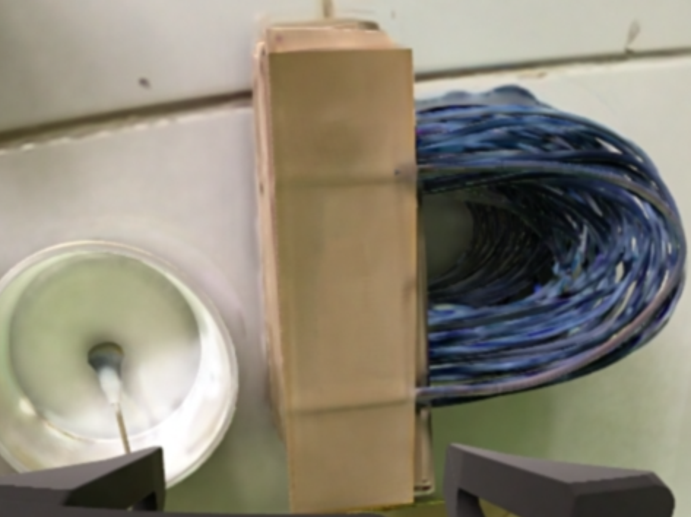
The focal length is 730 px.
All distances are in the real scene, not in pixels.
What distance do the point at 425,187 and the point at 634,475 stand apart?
0.470 ft

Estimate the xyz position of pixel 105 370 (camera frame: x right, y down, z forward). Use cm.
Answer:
(-9.9, 4.7, 28.8)

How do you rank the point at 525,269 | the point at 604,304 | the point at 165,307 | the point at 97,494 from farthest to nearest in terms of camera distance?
the point at 525,269
the point at 165,307
the point at 604,304
the point at 97,494

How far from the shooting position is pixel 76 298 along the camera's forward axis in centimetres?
28.9

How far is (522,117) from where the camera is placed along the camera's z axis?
0.265 m

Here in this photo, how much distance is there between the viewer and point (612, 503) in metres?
0.110

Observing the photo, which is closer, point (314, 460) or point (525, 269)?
point (314, 460)

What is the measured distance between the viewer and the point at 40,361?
291 millimetres

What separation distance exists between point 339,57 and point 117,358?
158mm

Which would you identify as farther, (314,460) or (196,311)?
(196,311)

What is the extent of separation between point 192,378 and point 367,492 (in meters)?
0.101

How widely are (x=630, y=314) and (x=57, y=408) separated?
24.4 centimetres

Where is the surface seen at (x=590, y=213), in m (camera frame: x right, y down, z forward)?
(0.105, -0.018, 0.298)

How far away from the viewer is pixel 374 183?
22.8cm

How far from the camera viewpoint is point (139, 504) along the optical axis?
6.49 inches

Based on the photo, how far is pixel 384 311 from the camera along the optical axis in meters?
0.239

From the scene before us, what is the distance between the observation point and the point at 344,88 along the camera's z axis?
0.221 meters
